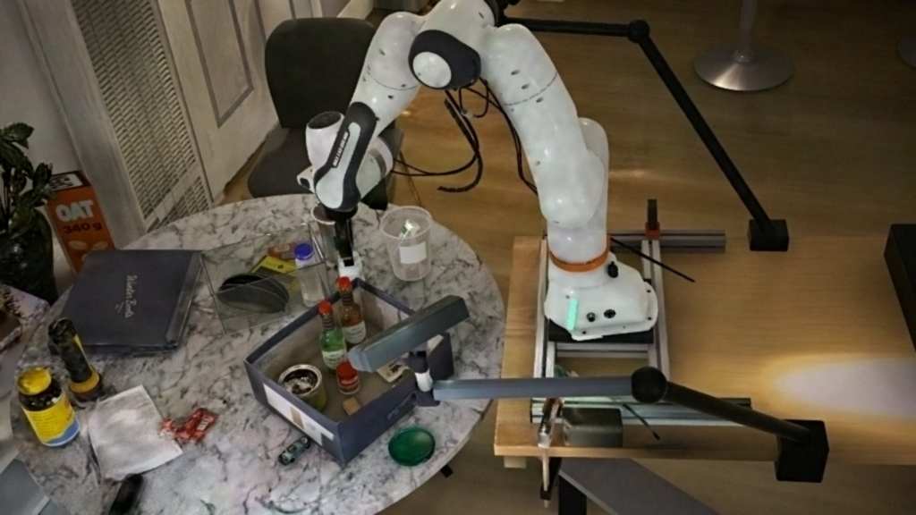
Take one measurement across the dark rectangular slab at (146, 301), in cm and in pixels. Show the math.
Real size: about 27.9 cm
Endpoints: (66, 301), (190, 301)
Size in pixels = 190 - 66 = 124 px
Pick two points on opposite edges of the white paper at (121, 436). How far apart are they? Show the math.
Real size: about 13.9 cm
Endpoints: (94, 448), (162, 419)
Size in pixels = sqrt((162 - 94)^2 + (448 - 419)^2) = 74 px
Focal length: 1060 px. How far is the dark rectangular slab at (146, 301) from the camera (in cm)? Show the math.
Distance = focal length * real size / size in pixels = 1060 * 27.9 / 124 = 238.5 cm
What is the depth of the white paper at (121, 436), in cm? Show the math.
Distance = focal length * real size / size in pixels = 1060 * 13.9 / 74 = 199.1 cm
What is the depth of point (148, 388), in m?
2.179
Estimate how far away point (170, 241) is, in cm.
255.5
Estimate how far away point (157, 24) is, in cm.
319.6
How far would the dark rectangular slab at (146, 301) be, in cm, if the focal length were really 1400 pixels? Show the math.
Distance = focal length * real size / size in pixels = 1400 * 27.9 / 124 = 315.0 cm
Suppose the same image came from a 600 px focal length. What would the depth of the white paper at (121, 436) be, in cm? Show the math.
Distance = focal length * real size / size in pixels = 600 * 13.9 / 74 = 112.7 cm
